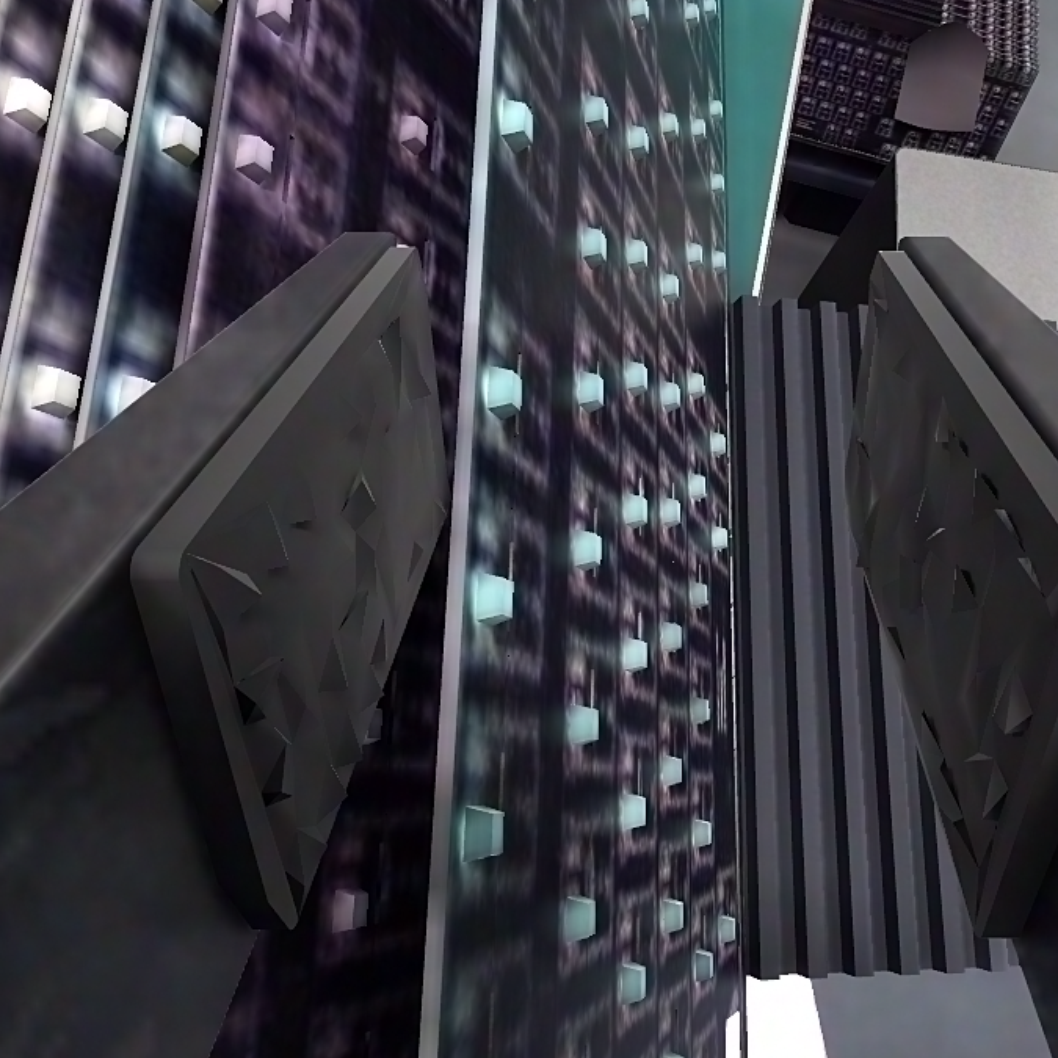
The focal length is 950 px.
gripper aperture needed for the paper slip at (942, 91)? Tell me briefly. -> The paper slip at (942, 91) is approximately 77 mm in width.
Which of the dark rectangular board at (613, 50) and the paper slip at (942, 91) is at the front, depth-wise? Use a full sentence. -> Of the dark rectangular board at (613, 50) and the paper slip at (942, 91), nearest the camera position is the dark rectangular board.
